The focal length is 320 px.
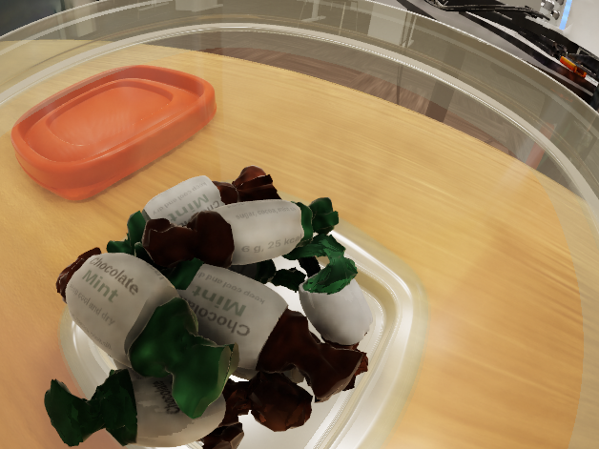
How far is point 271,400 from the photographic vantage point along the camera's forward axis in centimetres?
5.1

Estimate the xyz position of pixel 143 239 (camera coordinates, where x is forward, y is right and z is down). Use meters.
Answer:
(0.062, -0.033, 0.003)

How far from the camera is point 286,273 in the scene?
0.083 metres

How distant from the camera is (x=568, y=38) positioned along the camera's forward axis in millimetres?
315

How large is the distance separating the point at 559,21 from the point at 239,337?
25.11 inches

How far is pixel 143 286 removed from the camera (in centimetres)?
4.5

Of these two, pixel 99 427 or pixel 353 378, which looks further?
pixel 353 378

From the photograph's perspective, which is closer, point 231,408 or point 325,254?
point 231,408

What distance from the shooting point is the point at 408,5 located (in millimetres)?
491

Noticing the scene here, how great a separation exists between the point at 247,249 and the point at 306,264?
0.026 meters

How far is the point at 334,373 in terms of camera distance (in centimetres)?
5.4

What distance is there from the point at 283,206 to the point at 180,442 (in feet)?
0.179

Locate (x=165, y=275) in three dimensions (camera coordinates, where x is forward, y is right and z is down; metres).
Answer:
(0.062, -0.028, 0.011)

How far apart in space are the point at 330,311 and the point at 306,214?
25 millimetres

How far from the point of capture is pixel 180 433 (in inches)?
1.55

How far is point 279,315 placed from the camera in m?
0.060
